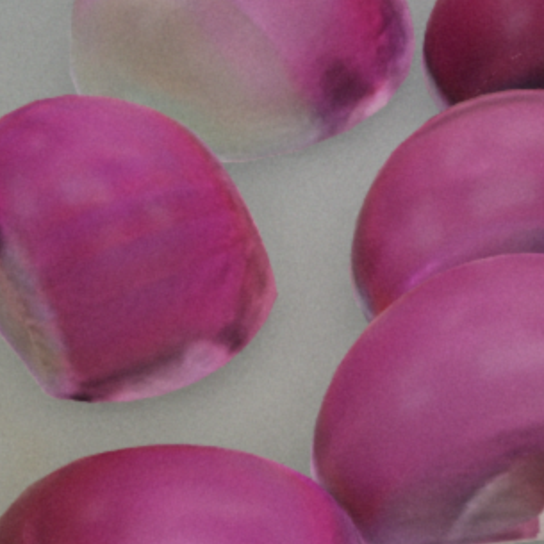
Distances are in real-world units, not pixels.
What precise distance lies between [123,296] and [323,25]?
5.6cm

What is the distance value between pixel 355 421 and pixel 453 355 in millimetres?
16

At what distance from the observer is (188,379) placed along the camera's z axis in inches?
18.68

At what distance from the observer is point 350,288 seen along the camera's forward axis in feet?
1.597

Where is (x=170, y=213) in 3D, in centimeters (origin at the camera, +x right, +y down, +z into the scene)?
(-1.3, -0.8, 47.0)

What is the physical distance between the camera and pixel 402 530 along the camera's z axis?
17.70 inches

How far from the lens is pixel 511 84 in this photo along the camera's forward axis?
496mm

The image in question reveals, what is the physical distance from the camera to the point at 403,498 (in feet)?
1.465

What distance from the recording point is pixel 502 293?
0.449 m

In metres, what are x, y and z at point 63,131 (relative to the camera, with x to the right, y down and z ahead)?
(-0.027, -0.018, 0.474)

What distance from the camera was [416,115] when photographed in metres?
0.509

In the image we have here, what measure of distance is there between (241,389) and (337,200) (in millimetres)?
36

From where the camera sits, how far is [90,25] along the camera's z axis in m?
0.510
